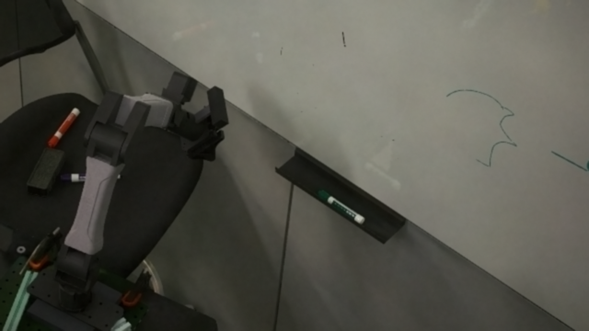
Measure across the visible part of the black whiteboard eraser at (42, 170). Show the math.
Real span ~ 5.3 cm
Edges: (34, 166), (55, 177)
Span in pixels = sqrt((55 - 34)**2 + (177 - 166)**2) = 24 px
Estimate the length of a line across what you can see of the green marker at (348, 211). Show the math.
Real span ~ 9.3 cm
Edges: (328, 198), (363, 221)
Span in pixels = sqrt((363 - 328)**2 + (221 - 198)**2) = 42 px
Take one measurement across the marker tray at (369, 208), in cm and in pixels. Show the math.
Real span ~ 30.5 cm
Edges: (288, 160), (396, 232)
Span in pixels = sqrt((396 - 288)**2 + (232 - 160)**2) = 130 px
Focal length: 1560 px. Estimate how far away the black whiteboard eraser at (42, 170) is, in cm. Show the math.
Distance = focal length * real span / span in pixels = 1560 * 5.3 / 24 = 344.5 cm
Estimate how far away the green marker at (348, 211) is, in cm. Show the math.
Distance = focal length * real span / span in pixels = 1560 * 9.3 / 42 = 345.4 cm
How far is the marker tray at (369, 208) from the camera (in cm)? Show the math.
Distance = focal length * real span / span in pixels = 1560 * 30.5 / 130 = 366.0 cm
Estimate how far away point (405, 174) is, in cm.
333.5
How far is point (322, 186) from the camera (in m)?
3.486
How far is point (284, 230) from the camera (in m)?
3.763
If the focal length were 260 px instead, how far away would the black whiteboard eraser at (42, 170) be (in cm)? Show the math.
Distance = focal length * real span / span in pixels = 260 * 5.3 / 24 = 57.4 cm
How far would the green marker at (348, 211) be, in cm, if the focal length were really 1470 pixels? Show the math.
Distance = focal length * real span / span in pixels = 1470 * 9.3 / 42 = 325.5 cm
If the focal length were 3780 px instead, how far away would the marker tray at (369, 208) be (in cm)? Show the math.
Distance = focal length * real span / span in pixels = 3780 * 30.5 / 130 = 886.8 cm
